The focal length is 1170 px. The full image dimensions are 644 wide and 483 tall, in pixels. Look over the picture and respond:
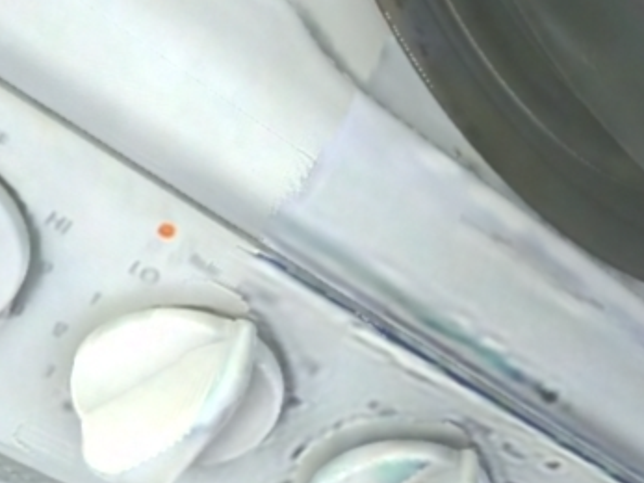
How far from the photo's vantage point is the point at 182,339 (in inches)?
10.40

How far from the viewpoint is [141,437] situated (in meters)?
0.265

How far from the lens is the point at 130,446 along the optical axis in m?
0.265

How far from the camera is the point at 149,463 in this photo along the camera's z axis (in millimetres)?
264

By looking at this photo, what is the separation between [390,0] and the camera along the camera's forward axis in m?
0.288

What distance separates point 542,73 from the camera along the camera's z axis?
0.367m

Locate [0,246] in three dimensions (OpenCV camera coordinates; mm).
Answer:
(-68, 1, 250)

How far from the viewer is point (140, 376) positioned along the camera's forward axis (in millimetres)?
270

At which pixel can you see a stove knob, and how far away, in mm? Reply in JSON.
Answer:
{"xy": [188, 376], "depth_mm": 265}

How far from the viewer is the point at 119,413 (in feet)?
0.897
